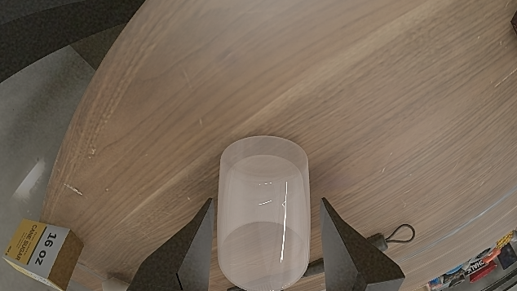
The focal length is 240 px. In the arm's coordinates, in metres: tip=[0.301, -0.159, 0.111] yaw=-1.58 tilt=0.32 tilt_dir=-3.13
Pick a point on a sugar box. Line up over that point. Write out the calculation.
Sugar box: at (60, 252)
Going straight down, the gripper lands at: (266, 167)
Offset right in the picture ≈ -0.311 m
Offset up in the picture ≈ -0.139 m
Picture right, in the arm's axes = (cos(yaw), sin(yaw)) = (cos(-1.58), sin(-1.58)) = (-0.009, -1.000)
Picture up, in the arm's axes = (-sin(yaw), cos(yaw)) = (1.000, -0.009)
Move = offset right × picture right + offset up × picture up = -0.311 × (-0.009, -1.000) + (-0.139) × (1.000, -0.009) = (-0.136, 0.312) m
Goal = tip + move = (0.301, -0.159) + (-0.136, 0.312) = (0.165, 0.153) m
Distance to move = √((-0.136)² + 0.312²) = 0.340 m
Lined up to begin with (within 0.02 m)? 0.340 ≥ 0.02, so no
